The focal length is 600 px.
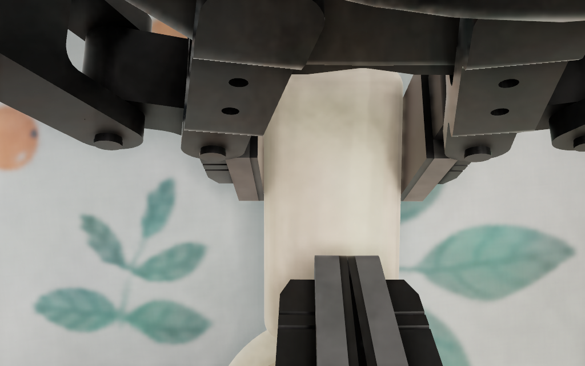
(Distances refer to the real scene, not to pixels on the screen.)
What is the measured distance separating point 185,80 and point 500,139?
0.058 meters

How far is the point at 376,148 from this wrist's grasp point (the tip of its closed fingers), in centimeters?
3.9

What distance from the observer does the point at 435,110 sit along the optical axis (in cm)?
11.9

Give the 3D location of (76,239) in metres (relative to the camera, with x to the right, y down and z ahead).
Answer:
(-0.070, 0.018, 0.194)

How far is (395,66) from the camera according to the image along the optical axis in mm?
85

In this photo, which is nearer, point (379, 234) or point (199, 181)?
point (379, 234)

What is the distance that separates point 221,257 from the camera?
0.639 ft

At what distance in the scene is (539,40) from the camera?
6.0cm

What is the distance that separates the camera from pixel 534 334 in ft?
0.650

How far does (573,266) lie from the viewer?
19.6cm

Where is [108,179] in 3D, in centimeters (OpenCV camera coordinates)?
(-5.9, -0.1, 19.2)

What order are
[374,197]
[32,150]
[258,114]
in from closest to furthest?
1. [258,114]
2. [374,197]
3. [32,150]

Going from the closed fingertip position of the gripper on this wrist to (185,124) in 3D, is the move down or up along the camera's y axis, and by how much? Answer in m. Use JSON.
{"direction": "up", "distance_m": 0.035}

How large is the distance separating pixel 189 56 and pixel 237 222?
109 mm

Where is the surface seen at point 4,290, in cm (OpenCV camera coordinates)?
(-9.4, 3.5, 19.6)

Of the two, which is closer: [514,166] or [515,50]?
[515,50]

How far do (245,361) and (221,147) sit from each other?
2.43 inches

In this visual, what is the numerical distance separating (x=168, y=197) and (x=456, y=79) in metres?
0.130

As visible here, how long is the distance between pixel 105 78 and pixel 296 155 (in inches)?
2.03

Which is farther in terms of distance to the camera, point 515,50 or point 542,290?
point 542,290

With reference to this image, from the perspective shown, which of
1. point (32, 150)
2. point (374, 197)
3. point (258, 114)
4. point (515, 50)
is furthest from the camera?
point (32, 150)

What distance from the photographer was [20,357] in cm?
19.8

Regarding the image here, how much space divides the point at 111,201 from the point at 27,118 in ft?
0.121

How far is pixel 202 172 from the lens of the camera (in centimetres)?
19.2

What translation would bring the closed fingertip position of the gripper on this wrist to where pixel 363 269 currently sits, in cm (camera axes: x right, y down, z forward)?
(0.3, -0.9, -0.6)

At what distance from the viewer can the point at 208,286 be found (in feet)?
0.643

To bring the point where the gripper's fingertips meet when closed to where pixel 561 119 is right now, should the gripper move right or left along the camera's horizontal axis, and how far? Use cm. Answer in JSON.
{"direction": "right", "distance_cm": 3.6}
